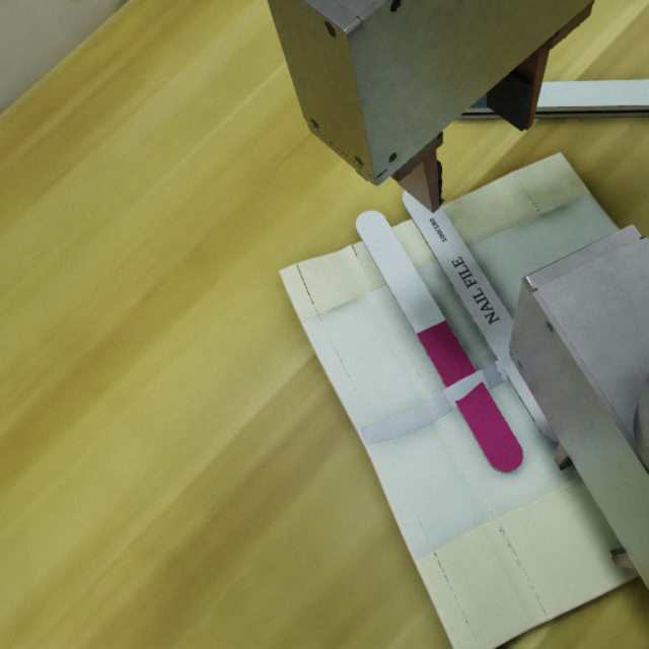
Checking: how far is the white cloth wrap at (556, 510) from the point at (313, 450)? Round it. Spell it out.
Thirteen centimetres.

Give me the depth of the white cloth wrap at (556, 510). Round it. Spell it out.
Thirty-six centimetres.

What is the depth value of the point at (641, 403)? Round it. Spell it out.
Twenty centimetres.

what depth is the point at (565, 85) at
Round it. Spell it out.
Forty-five centimetres.

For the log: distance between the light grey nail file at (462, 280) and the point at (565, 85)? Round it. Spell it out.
Fifteen centimetres.

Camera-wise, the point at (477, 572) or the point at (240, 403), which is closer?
The point at (477, 572).

